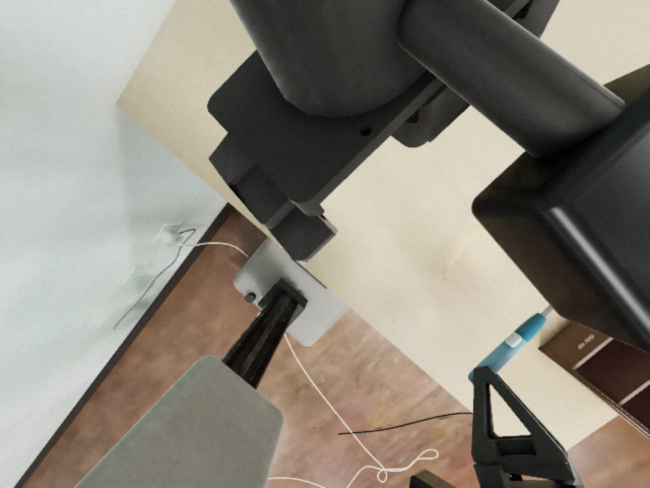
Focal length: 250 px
Measured from the camera, is point (258, 296) farther than point (606, 328)? Yes or no?
=> Yes.
How much distance lies between point (312, 68) and point (571, 266), point to point, in inches? Leave out the unit.
=> 2.8
Nearer to camera: point (252, 86), or point (571, 266)?
=> point (571, 266)
Compute the norm of the vector from point (541, 483) to point (252, 86). Use inches. Leave out the unit.
=> 15.3
Compare point (541, 483) with point (631, 150): which one is closer to the camera?
=> point (631, 150)
Point (312, 68) is how far from the camera, in inches? Leave out the unit.
=> 2.4
Give the 3D distance separating point (606, 328) and point (258, 296). Use inches. Leave out the unit.
=> 43.7
